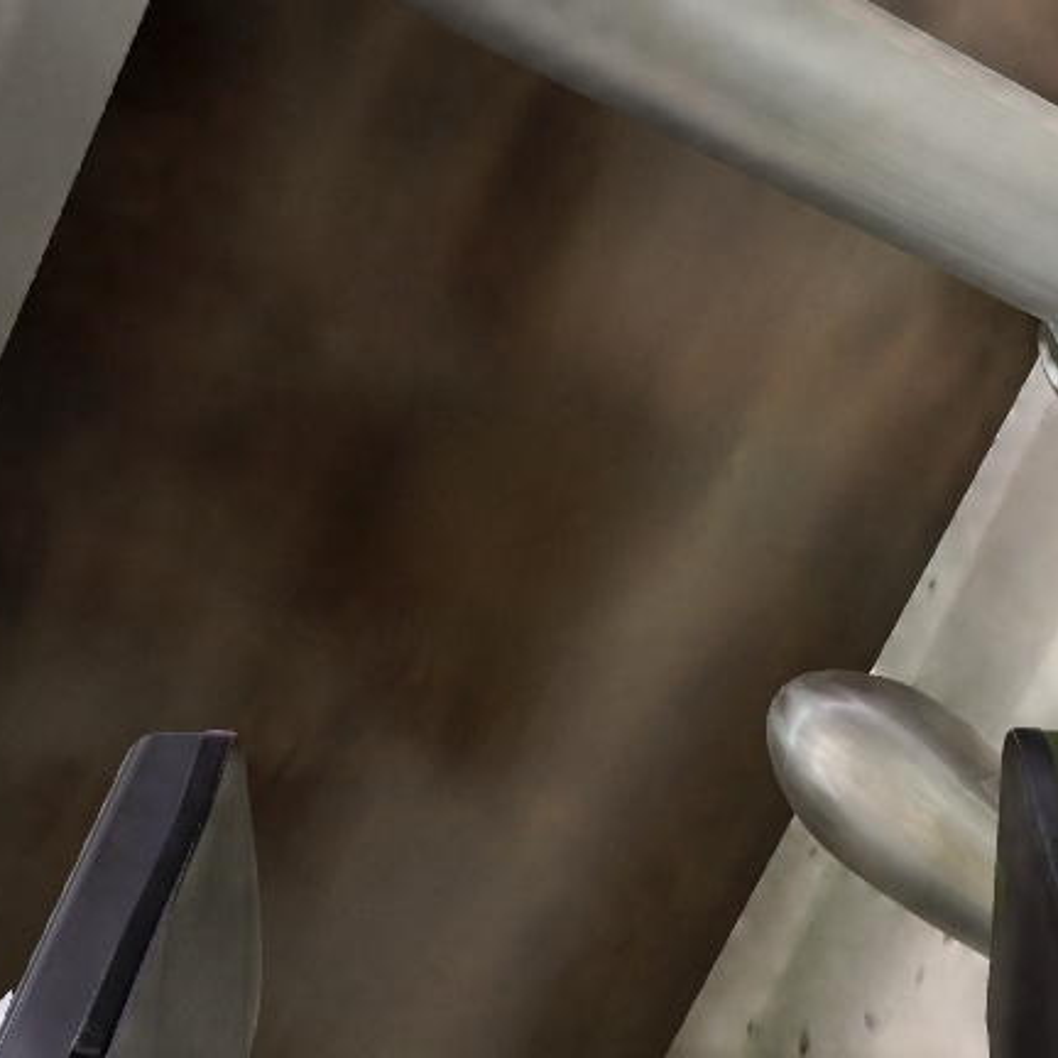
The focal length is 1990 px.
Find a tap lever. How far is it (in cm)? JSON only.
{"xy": [931, 789], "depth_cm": 20.6}
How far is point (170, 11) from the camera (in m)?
0.248
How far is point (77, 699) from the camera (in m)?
0.276
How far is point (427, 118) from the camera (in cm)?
26.4
